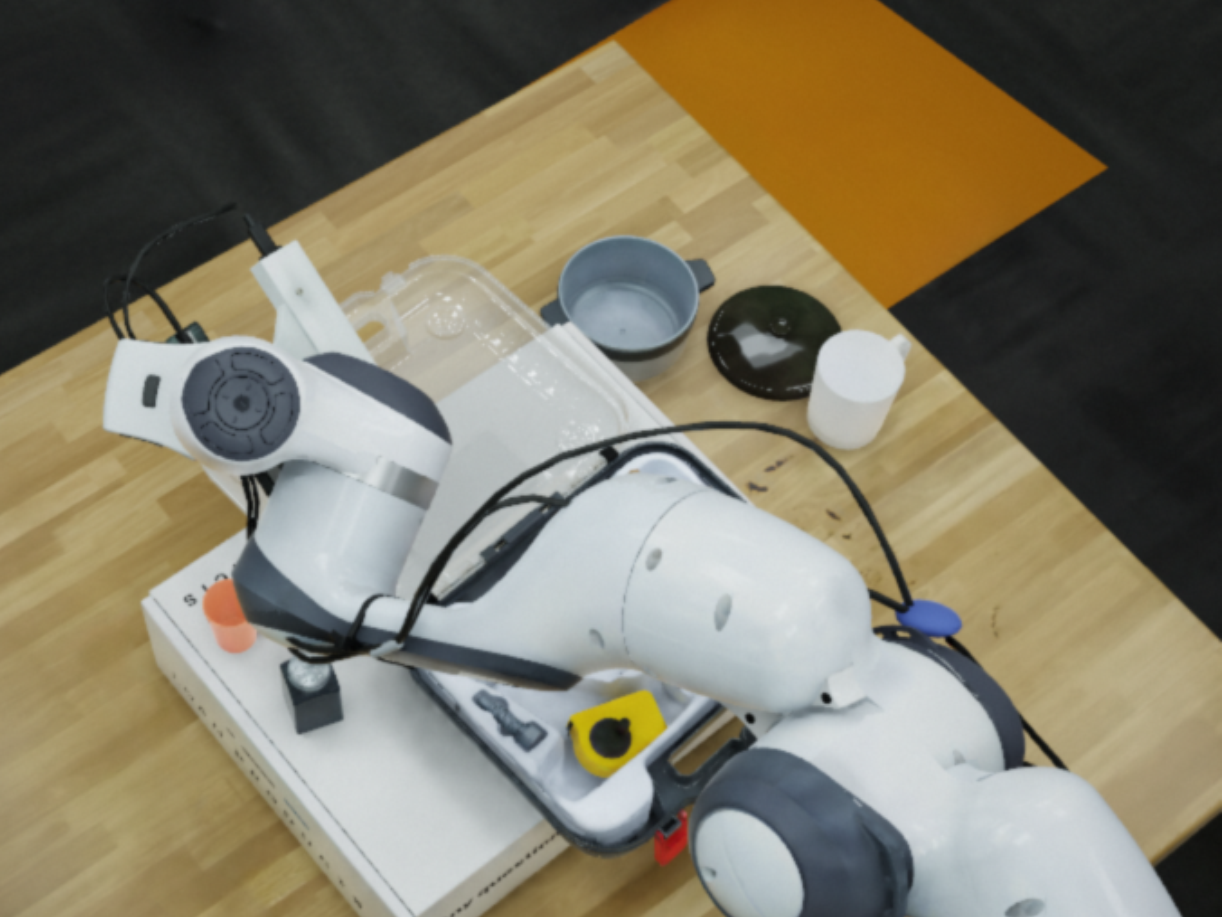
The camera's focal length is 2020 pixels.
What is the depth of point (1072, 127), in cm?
291.7
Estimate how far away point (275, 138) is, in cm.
283.5
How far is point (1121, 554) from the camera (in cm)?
170.5
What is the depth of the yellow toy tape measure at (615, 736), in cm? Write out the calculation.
True size ≈ 6.7 cm
Edges: (574, 751), (663, 719)
Size in pixels = √((663 − 574)² + (751 − 719)²) = 95 px
Distance from the camera = focal length × true size ÷ size in pixels = 2020 × 6.7 ÷ 95 = 142.5 cm
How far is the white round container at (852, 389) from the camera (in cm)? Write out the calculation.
True size ≈ 10.5 cm
Edges: (844, 448), (868, 331)
Size in pixels = √((868 − 844)² + (448 − 331)²) = 119 px
Distance from the camera = focal length × true size ÷ size in pixels = 2020 × 10.5 ÷ 119 = 178.2 cm
